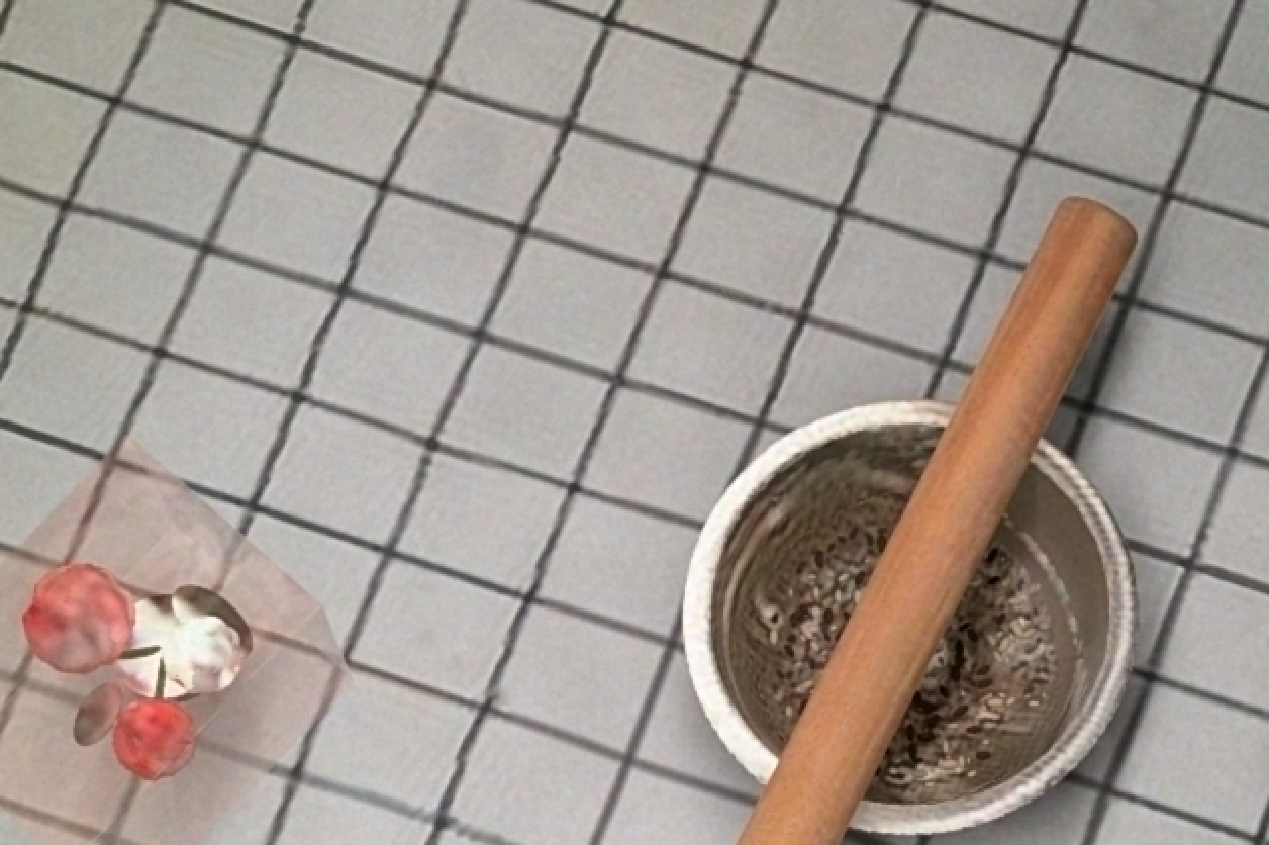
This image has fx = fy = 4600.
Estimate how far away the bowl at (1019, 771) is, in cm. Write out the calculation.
Physical size ~ 11.2 cm
Edge pixels: (951, 830), (1110, 509)
Size in the image = sqrt((1110 - 951)**2 + (830 - 509)**2) = 358 px
Distance = focal length * physical size / size in the image = 4600 * 11.2 / 358 = 143.9 cm
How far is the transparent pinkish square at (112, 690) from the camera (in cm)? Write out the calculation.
Physical size ~ 10.9 cm
Edge pixels: (1, 808), (253, 543)
Size in the image = sqrt((253 - 1)**2 + (808 - 543)**2) = 366 px
Distance = focal length * physical size / size in the image = 4600 * 10.9 / 366 = 137.0 cm
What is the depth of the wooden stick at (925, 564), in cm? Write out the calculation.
Physical size ~ 2.7 cm
Edge pixels: (887, 545), (967, 585)
Size in the image = sqrt((967 - 887)**2 + (585 - 545)**2) = 89 px
Distance = focal length * physical size / size in the image = 4600 * 2.7 / 89 = 139.6 cm
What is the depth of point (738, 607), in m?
1.438
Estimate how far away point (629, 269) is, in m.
1.500
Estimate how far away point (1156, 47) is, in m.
1.510
